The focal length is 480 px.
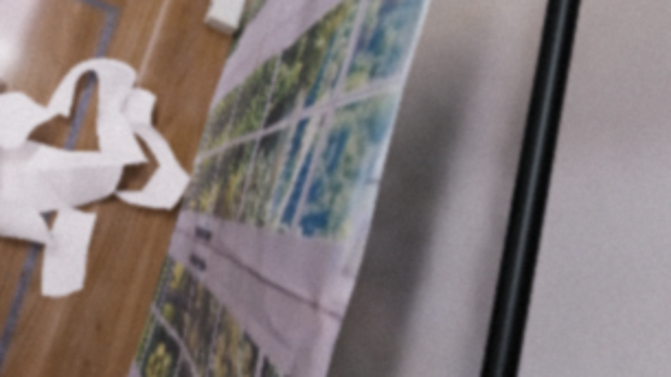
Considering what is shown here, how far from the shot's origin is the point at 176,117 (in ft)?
3.45

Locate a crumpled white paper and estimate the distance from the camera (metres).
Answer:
(75,174), 0.861 metres

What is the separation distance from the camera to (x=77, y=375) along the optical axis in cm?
90.6

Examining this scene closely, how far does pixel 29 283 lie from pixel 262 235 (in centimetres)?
68.0

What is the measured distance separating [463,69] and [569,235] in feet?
2.33

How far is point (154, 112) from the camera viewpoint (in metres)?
1.02

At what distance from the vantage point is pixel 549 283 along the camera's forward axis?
4.259ft

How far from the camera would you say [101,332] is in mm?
937

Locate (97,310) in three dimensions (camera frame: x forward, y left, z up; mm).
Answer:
(934, 508, -261)

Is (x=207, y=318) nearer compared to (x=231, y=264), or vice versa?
(x=231, y=264)

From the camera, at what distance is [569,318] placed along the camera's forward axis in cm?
123.6

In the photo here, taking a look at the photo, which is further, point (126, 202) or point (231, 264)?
point (126, 202)

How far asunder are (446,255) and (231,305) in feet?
3.66

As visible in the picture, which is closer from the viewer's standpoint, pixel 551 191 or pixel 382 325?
pixel 551 191

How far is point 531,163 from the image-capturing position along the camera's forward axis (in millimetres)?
373

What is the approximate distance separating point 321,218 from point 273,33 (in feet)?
1.33

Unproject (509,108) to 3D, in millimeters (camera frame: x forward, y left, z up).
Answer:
(1575, -455, 230)

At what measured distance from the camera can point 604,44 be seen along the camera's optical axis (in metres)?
1.41
